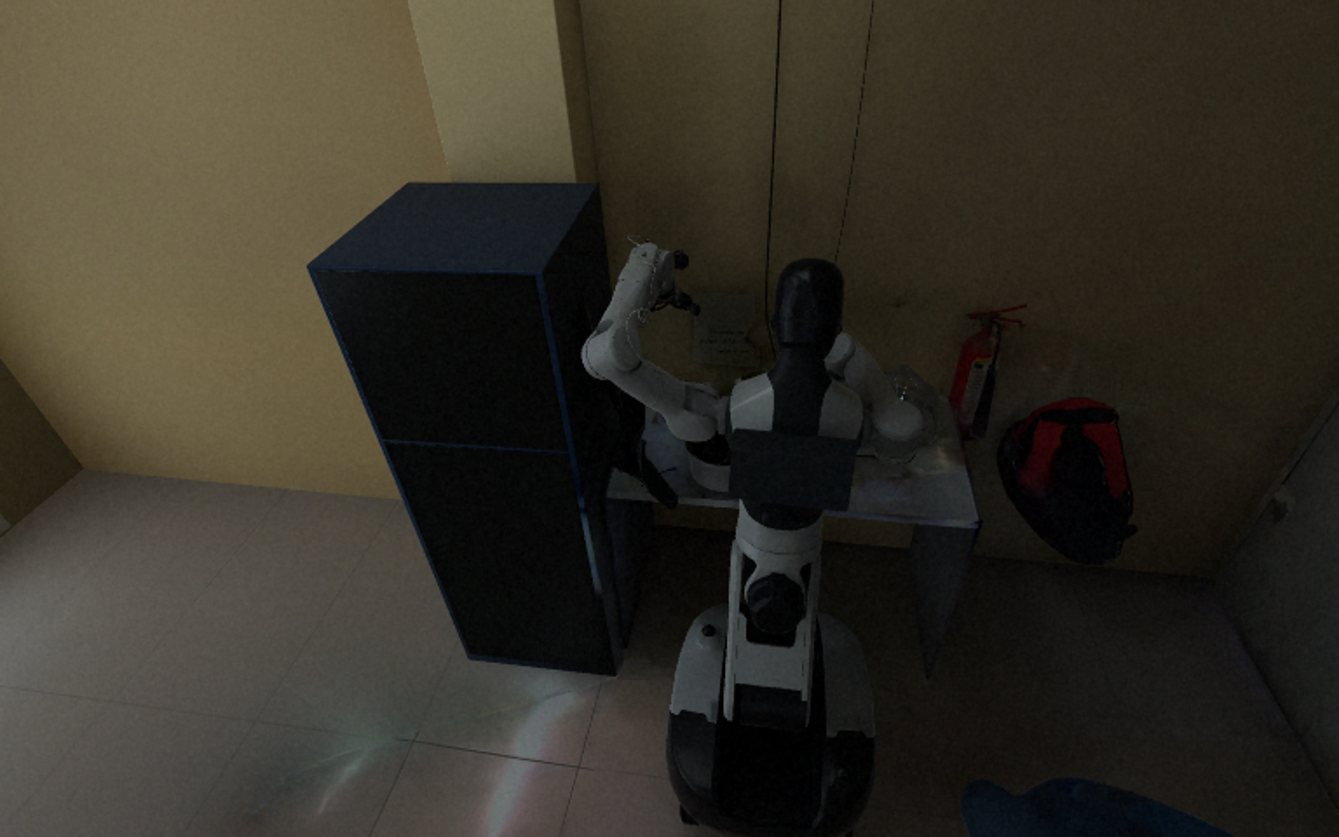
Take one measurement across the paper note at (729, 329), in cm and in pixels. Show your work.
Actual size ~ 19.7 cm
Edges: (694, 328), (749, 330)
Size in the image = sqrt((749 - 694)**2 + (330 - 328)**2) = 55 px
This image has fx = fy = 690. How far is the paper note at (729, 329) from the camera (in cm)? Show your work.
Depth = focal length * actual size / size in the image = 690 * 19.7 / 55 = 247.1 cm
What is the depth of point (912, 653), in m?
2.58
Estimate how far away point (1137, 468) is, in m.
2.52
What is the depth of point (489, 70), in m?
1.82
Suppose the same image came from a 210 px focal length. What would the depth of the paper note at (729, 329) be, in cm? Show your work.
Depth = focal length * actual size / size in the image = 210 * 19.7 / 55 = 75.2 cm
